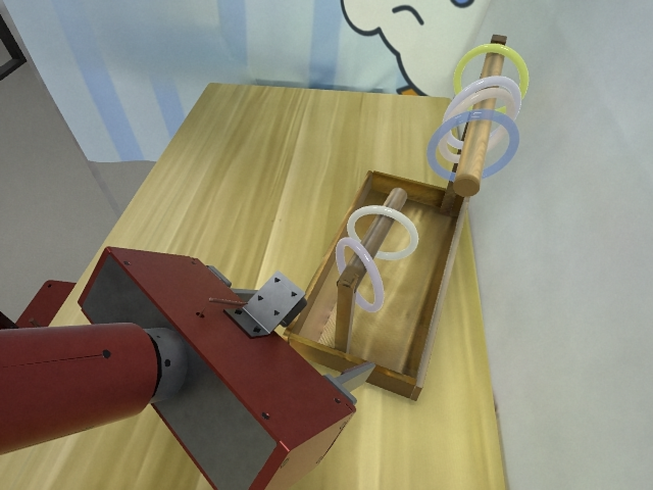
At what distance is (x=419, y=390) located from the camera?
38.5 centimetres

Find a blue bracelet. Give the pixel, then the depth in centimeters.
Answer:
(467, 116), 30.2 centimeters

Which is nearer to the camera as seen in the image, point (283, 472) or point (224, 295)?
point (283, 472)

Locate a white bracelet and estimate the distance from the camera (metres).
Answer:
(372, 208), 0.375 metres

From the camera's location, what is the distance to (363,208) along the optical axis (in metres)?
0.381

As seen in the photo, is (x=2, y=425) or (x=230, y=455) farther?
(x=230, y=455)

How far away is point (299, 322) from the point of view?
0.440m

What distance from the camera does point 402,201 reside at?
39.8 cm

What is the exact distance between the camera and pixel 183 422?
19.6 centimetres

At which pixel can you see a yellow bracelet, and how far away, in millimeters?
(523, 83), 378 millimeters

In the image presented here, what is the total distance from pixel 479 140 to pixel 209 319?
0.222 m

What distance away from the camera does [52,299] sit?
1043 mm

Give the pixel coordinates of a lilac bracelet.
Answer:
[378,296]

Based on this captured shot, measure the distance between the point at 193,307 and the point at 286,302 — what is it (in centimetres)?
5.7

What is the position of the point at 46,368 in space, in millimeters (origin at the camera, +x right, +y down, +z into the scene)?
(-98, 43, 140)

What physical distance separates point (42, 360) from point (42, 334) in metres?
0.013

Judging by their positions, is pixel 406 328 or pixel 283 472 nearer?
pixel 283 472

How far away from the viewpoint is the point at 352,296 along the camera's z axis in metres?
0.327

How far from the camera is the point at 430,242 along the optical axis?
53.9cm

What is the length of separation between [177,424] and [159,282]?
3.19 inches

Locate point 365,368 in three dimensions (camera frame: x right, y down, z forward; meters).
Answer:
(0.032, 0.099, 0.323)
